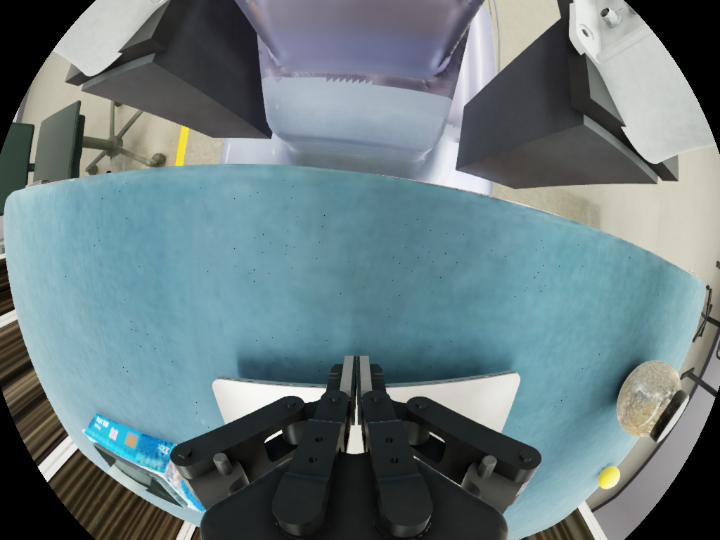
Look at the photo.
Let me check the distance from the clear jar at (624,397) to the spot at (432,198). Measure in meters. 0.324 m
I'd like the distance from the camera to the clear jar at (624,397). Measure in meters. 0.162 m
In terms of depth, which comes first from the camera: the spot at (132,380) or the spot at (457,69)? The spot at (132,380)
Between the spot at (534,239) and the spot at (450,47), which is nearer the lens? The spot at (534,239)
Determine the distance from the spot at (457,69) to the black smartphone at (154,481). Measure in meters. 0.614 m
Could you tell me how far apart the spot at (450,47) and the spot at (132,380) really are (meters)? 0.471 m
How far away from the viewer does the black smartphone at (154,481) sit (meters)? 0.164 m
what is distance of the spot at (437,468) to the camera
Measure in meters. 0.080 m
